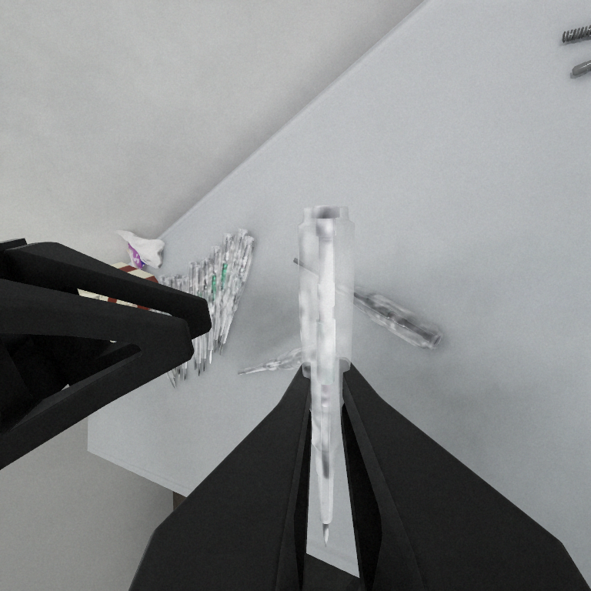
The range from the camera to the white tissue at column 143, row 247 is 46.7 cm.
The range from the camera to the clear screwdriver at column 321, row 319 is 8.3 cm.
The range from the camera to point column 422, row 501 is 4.2 cm.
